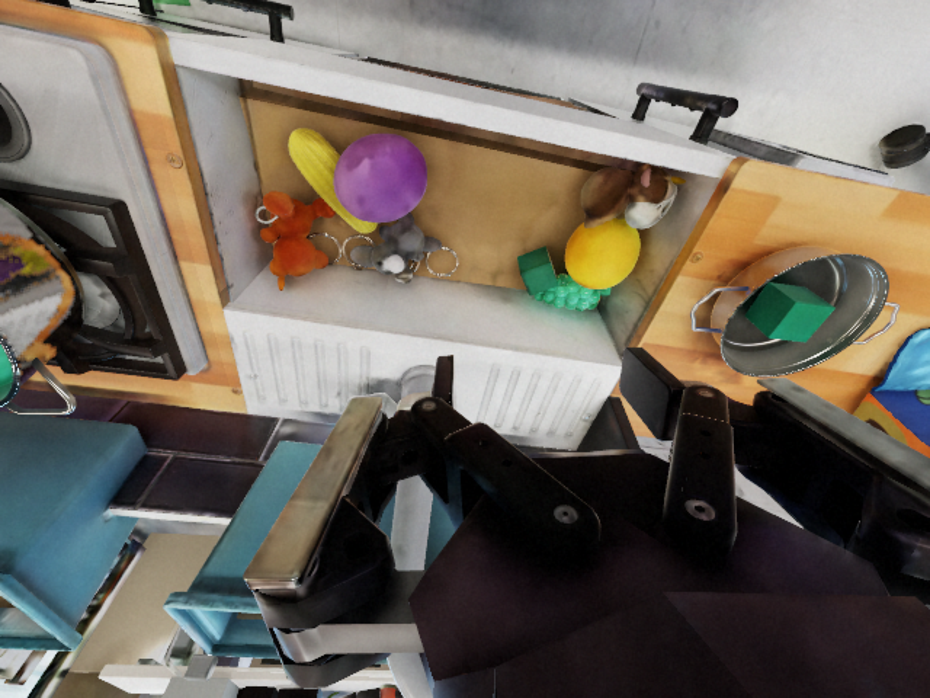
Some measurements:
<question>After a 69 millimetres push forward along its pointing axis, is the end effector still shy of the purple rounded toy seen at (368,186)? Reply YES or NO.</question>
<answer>YES.</answer>
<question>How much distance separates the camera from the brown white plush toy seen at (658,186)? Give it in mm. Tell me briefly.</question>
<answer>I'd estimate 265 millimetres.</answer>
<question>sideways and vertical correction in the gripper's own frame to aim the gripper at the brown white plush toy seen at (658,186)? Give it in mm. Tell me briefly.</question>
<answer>Move the gripper 107 millimetres right and 70 millimetres up.</answer>
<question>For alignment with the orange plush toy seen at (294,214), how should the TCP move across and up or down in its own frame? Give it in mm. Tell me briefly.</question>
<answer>The gripper should go 168 millimetres left and 50 millimetres up.</answer>
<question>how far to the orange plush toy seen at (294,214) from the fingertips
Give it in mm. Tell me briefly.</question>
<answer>Around 245 millimetres to the orange plush toy seen at (294,214).</answer>
